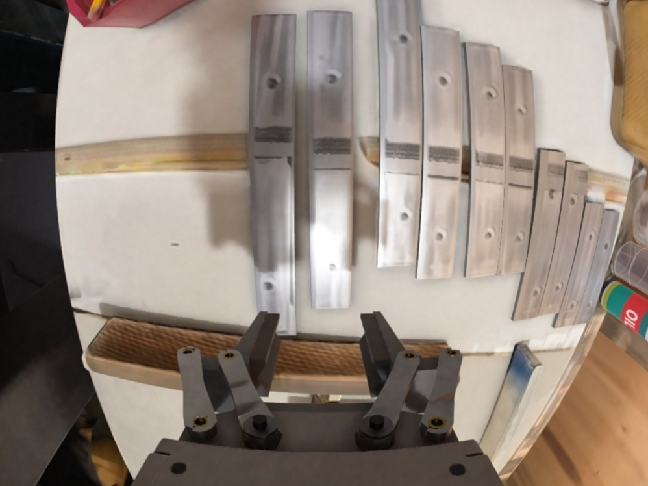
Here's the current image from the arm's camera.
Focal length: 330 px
Question: I'd like the distance from the camera to the spot at (18, 379). Use mm.
Answer: 238 mm

Question: Need to know if the loose metal bar seen at (275, 39) is further from the camera than the spot at (6, 219). (yes/no)
Answer: no

Question: What is the depth value of the spot at (419, 367), in mm?
Answer: 130 mm

Question: What's the camera depth reading for the spot at (573, 243), in mm?
Answer: 271 mm

